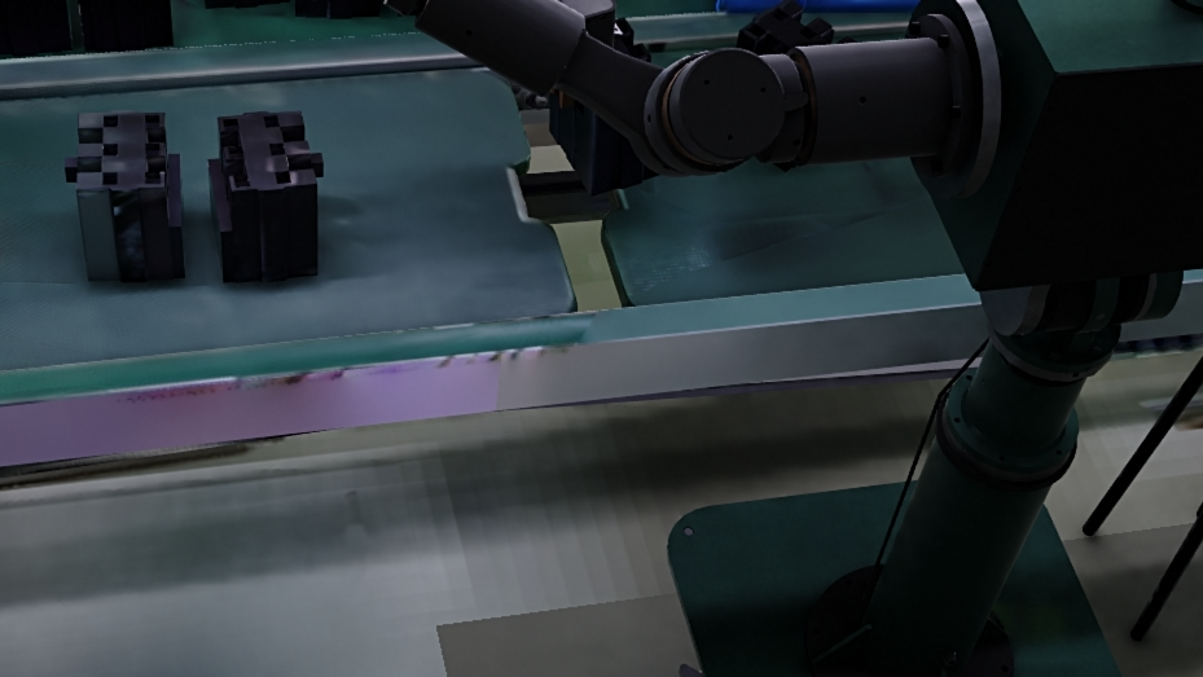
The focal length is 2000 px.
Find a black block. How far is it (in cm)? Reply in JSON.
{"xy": [140, 185], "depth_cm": 188.8}
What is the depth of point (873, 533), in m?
2.484
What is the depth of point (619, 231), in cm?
210.0
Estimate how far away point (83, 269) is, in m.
1.986
